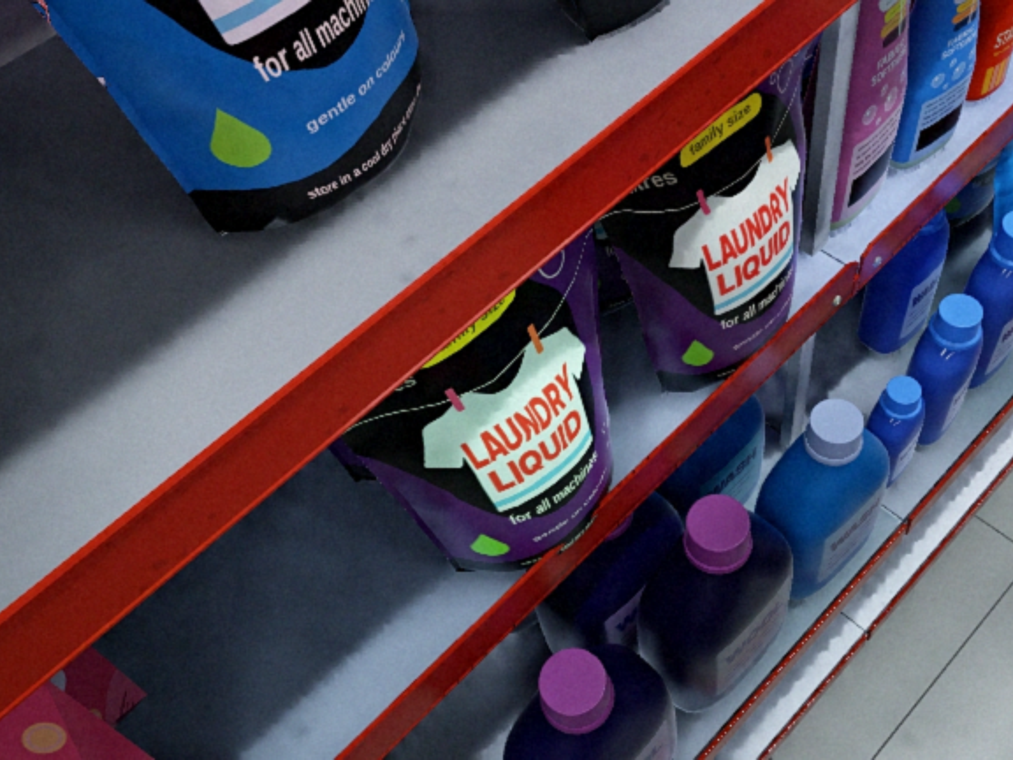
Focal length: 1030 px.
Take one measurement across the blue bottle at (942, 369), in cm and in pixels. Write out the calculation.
True size ≈ 6.6 cm
Endpoints: (911, 357), (970, 380)
Size in the image = √((970 - 911)² + (380 - 357)²) = 63 px
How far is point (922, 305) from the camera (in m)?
1.135
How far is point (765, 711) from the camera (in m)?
1.296
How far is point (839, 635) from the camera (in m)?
1.341
